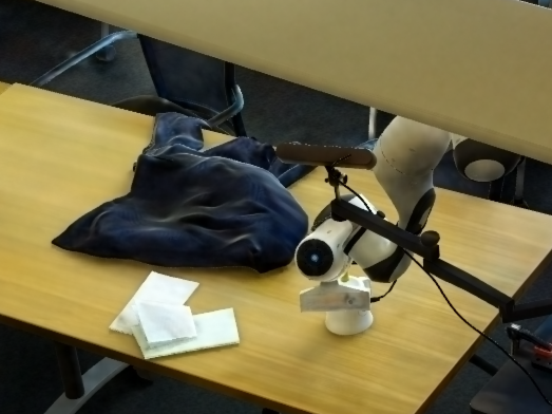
- Tell me the distance between the camera and the dark navy jacket located at 190,204.
(A) 7.31 m
(B) 4.80 m
- B
- Verify: the paper towel located at 163,317 has smaller depth from the camera than the surface at 27,353.
(A) No
(B) Yes
- B
- Depth estimate for the surface at 250,372, please.
(A) 4.38 m
(B) 2.90 m
(C) 1.92 m
- A
- Quick one: the surface at 8,338 or the surface at 480,359, which is farther out from the camera?
(A) the surface at 480,359
(B) the surface at 8,338
- B
- What is the depth value of the surface at 391,398?
(A) 2.38 m
(B) 4.26 m
- B
